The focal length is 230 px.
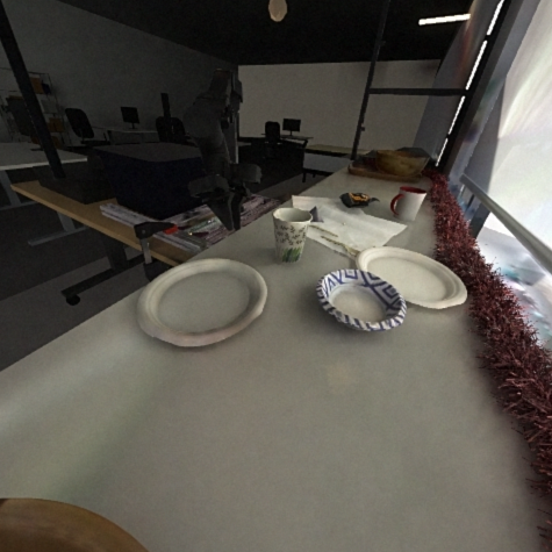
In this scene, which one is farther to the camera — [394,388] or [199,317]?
[199,317]

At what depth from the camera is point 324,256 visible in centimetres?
58.1

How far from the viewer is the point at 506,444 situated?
11.50 inches

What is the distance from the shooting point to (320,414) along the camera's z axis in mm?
302

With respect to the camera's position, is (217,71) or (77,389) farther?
(217,71)

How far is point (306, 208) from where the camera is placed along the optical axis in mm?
841

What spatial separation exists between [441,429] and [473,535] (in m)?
0.079

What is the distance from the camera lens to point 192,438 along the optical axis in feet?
0.903

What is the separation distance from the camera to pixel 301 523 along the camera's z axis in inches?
9.31

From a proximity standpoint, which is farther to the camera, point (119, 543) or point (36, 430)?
point (36, 430)

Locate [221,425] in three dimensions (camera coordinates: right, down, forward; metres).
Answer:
(-0.061, 0.156, 0.286)

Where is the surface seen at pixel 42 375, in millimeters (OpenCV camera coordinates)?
(-294, 115, 312)

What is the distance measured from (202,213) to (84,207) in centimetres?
48.2

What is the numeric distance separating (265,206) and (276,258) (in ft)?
1.484

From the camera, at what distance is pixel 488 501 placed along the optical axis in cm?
25.6

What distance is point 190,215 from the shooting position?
0.809 m

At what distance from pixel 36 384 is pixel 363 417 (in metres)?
0.397
